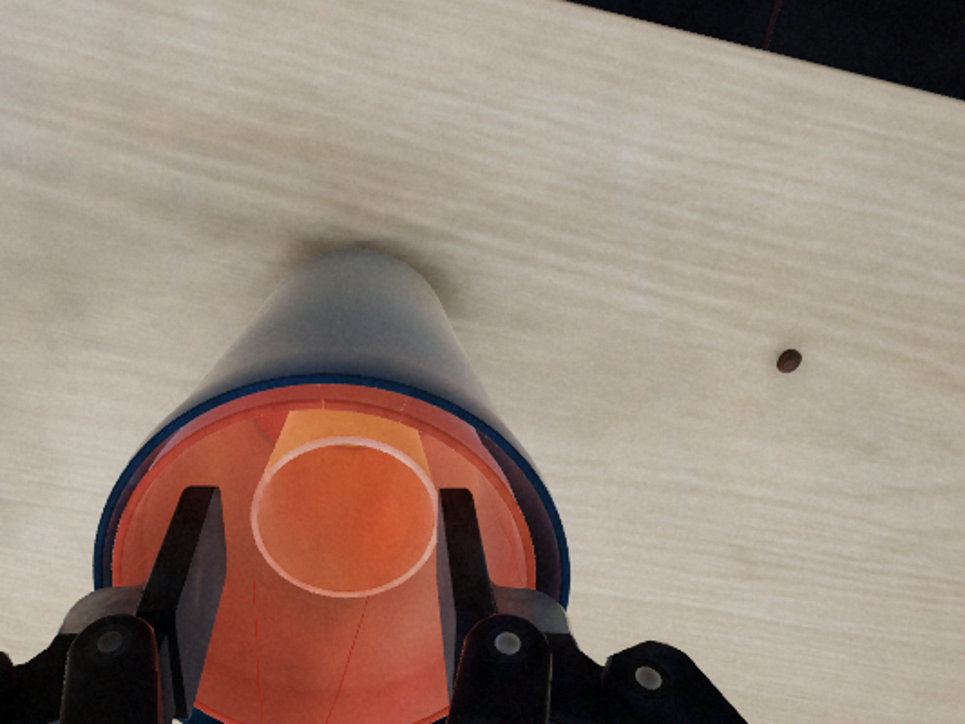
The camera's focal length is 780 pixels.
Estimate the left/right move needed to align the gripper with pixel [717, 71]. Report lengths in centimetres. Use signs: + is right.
11

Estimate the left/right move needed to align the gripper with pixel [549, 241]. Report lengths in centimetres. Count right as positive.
6

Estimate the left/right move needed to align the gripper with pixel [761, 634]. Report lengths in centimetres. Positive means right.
15

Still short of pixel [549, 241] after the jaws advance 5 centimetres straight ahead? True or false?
True.

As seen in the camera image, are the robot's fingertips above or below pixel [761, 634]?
Above.

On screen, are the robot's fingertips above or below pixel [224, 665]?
Above.

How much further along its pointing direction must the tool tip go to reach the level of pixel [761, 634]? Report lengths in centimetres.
10

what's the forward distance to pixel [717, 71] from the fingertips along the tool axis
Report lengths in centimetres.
10

